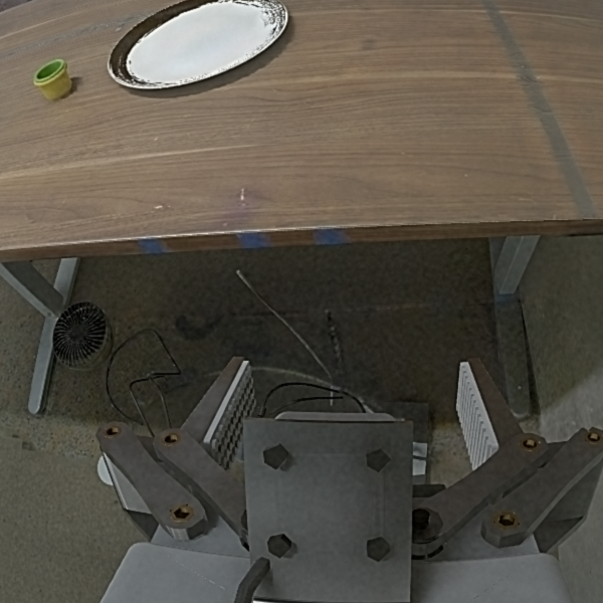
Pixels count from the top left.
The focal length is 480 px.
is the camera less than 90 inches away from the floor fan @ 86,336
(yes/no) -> Yes
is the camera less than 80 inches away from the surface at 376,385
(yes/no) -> Yes
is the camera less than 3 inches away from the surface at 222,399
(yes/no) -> No
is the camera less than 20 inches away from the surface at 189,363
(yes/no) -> No
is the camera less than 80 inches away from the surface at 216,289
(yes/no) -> Yes
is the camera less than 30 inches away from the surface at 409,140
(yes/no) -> Yes
